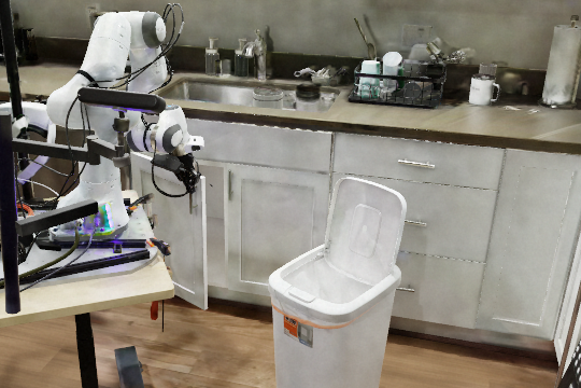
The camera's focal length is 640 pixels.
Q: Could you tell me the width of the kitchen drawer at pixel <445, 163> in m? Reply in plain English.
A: 0.15 m or so.
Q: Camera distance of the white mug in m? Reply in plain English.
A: Maybe 2.49 m.
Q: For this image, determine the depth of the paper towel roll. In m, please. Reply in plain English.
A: 2.40 m.
